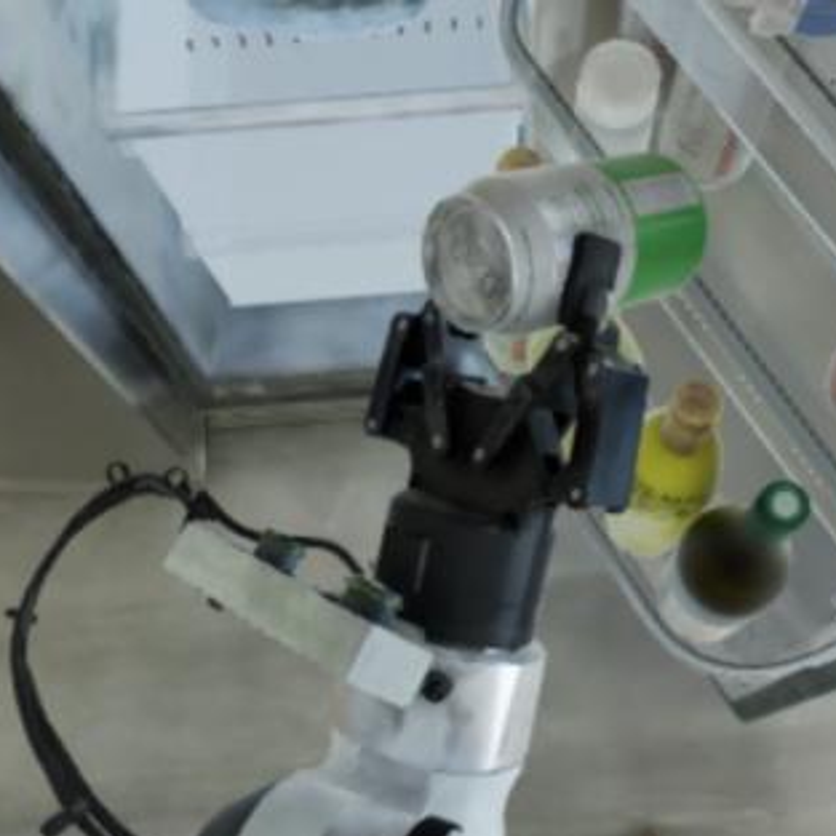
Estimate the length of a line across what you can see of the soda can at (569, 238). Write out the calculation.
Real size ≈ 12.6 cm
Endpoints: (425, 275), (705, 205)
Apparent size = √((705 - 425)² + (275 - 205)²) = 289 px
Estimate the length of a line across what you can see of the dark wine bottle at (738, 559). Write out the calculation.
Real size ≈ 7.0 cm
Endpoints: (697, 518), (776, 597)
Apparent size = √((776 - 697)² + (597 - 518)²) = 112 px
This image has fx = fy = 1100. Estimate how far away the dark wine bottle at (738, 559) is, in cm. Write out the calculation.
Depth = focal length × real size / apparent size = 1100 × 7.0 / 112 = 68.8 cm
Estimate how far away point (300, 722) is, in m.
1.45
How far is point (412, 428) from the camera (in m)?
0.50
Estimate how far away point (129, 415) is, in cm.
124.7
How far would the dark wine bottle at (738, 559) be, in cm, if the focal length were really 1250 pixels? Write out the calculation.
Depth = focal length × real size / apparent size = 1250 × 7.0 / 112 = 78.1 cm
